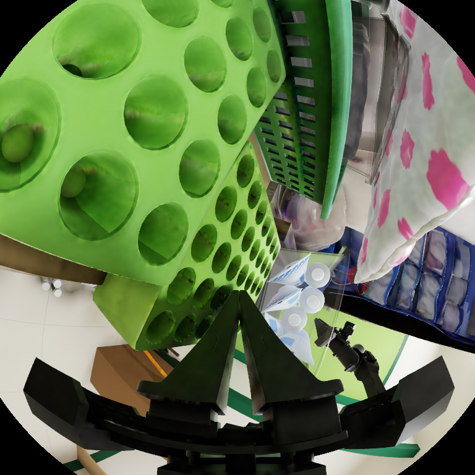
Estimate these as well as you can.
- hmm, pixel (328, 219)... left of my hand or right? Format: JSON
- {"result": "right"}
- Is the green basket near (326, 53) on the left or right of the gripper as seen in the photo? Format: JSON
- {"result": "right"}
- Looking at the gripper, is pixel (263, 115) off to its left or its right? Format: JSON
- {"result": "right"}
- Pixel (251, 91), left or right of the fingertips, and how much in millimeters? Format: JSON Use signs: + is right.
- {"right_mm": 4}
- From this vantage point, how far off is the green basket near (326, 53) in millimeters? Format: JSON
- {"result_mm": 50}
